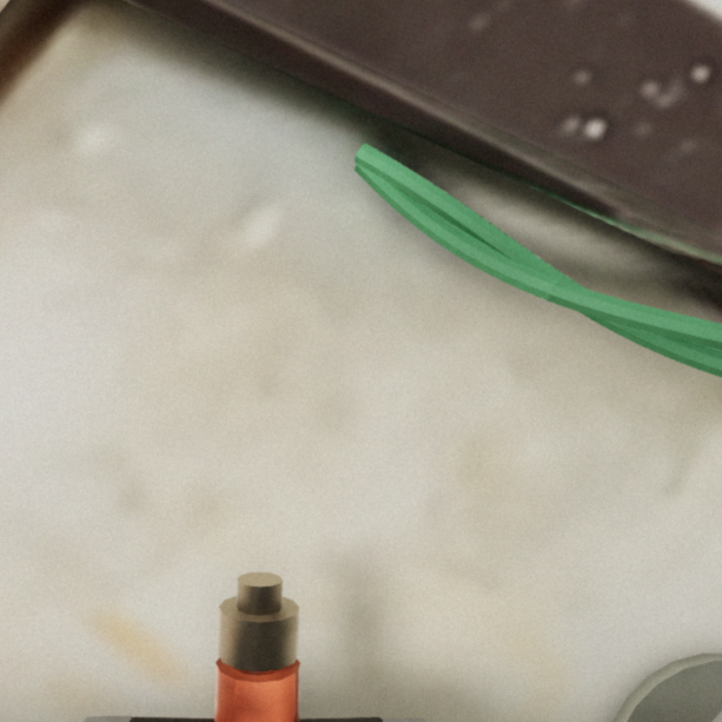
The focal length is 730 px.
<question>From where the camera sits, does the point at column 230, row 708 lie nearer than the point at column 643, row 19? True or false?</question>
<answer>true</answer>
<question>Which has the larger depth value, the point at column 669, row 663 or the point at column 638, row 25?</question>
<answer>point at column 669, row 663</answer>
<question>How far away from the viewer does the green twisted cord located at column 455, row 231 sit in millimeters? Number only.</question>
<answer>117</answer>
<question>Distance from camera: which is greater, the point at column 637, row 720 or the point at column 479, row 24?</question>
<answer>point at column 637, row 720</answer>
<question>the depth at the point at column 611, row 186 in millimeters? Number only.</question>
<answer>110</answer>
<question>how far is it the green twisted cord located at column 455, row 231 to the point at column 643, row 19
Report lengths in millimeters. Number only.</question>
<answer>40</answer>
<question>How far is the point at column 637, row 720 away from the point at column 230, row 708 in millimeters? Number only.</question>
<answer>84</answer>
